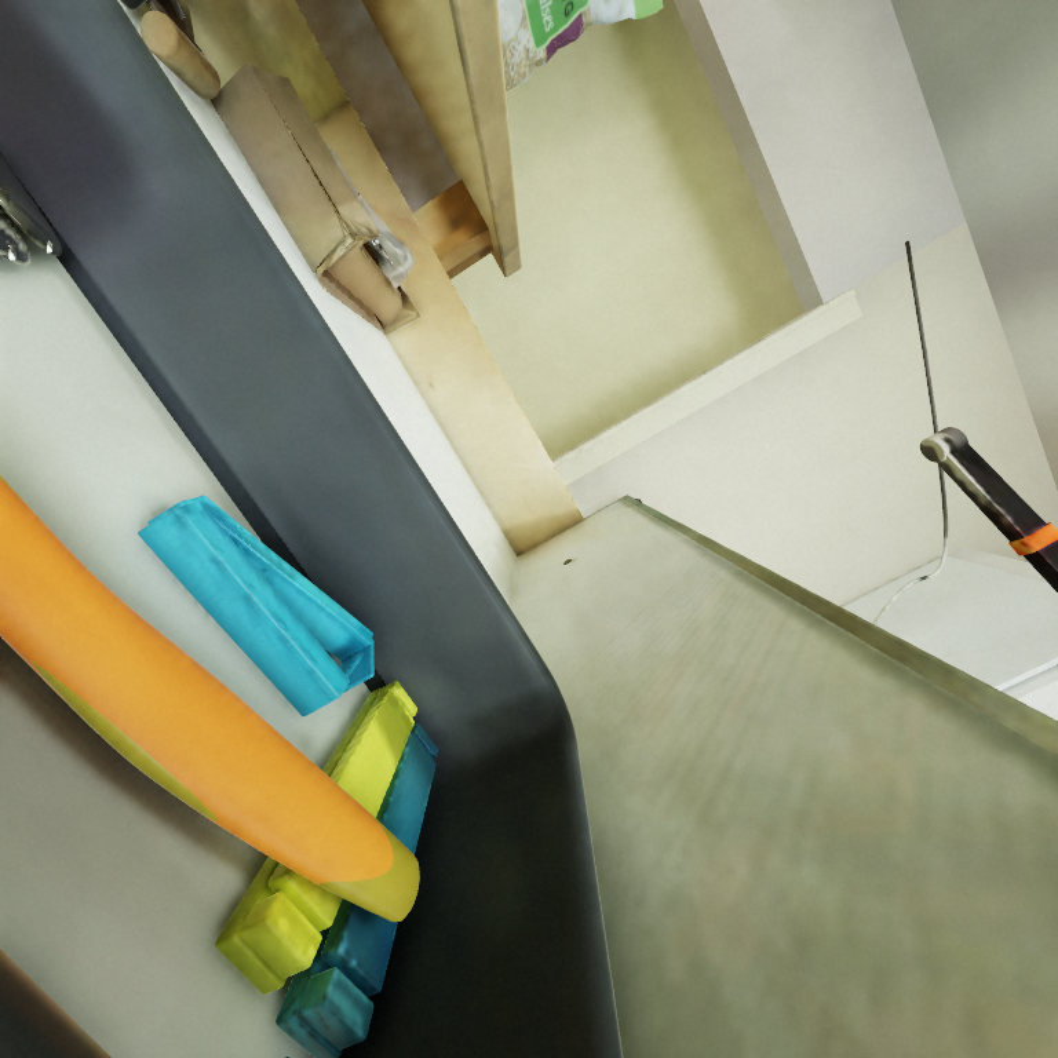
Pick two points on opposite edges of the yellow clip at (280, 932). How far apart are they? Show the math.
Physical size ≈ 1.4 cm
Edges: (238, 906), (315, 954)
Size in the image = √((315 − 238)² + (954 − 906)²) = 91 px
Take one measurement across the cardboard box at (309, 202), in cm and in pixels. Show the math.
Physical size ≈ 6.1 cm
Edges: (281, 219), (347, 180)
Size in the image = √((347 − 281)² + (219 − 180)²) = 77 px
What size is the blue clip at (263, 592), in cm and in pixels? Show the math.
Physical size ≈ 5.4 cm
Edges: (179, 501), (350, 688)
Size in the image = √((350 − 179)² + (688 − 501)²) = 253 px
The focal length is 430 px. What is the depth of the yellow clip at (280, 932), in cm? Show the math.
Distance = focal length × physical size / size in the image = 430 × 1.4 / 91 = 6.6 cm
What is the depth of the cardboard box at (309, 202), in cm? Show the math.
Distance = focal length × physical size / size in the image = 430 × 6.1 / 77 = 34.1 cm
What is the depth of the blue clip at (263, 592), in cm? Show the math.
Distance = focal length × physical size / size in the image = 430 × 5.4 / 253 = 9.2 cm
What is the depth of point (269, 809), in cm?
6.8
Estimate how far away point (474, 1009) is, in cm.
6.9
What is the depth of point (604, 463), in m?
1.777
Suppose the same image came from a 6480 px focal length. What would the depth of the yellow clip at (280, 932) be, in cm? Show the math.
Distance = focal length × physical size / size in the image = 6480 × 1.4 / 91 = 99.7 cm
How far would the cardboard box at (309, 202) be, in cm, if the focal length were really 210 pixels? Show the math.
Distance = focal length × physical size / size in the image = 210 × 6.1 / 77 = 16.6 cm
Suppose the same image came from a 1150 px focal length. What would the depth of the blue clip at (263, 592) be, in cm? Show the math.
Distance = focal length × physical size / size in the image = 1150 × 5.4 / 253 = 24.5 cm
